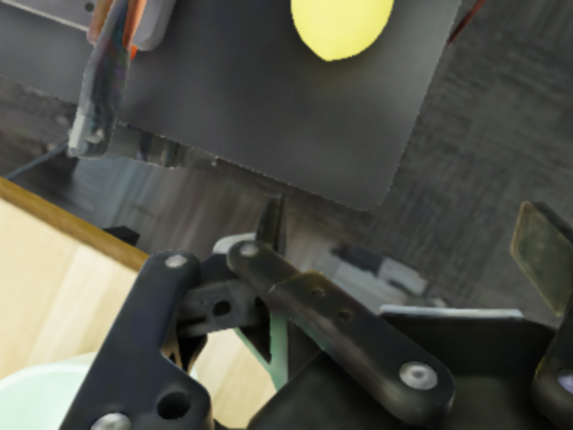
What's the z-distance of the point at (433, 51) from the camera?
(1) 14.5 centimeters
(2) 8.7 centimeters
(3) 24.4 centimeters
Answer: (3) 24.4 centimeters
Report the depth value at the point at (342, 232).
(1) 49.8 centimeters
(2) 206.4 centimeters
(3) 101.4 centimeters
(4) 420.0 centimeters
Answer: (3) 101.4 centimeters
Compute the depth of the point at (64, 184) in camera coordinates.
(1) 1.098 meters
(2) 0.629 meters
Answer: (1) 1.098 meters
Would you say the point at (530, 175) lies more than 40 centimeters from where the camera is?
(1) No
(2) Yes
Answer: (2) Yes
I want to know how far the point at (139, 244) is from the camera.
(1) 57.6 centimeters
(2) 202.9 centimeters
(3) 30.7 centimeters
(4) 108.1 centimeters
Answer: (4) 108.1 centimeters
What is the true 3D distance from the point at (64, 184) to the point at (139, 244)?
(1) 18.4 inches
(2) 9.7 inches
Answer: (2) 9.7 inches
